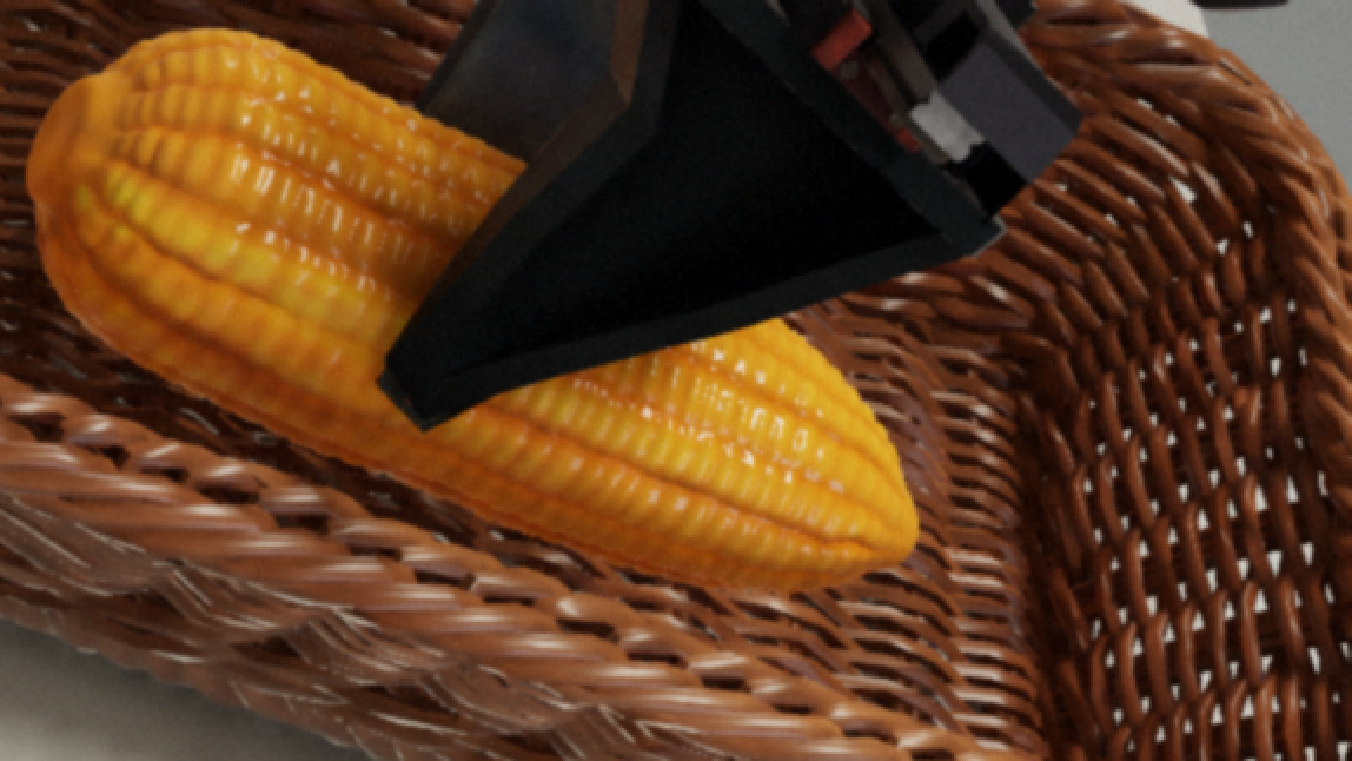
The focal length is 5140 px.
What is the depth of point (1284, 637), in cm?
78.1
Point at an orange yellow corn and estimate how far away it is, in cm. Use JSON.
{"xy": [222, 225], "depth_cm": 67.2}
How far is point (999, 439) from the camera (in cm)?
84.3
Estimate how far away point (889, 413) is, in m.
0.83
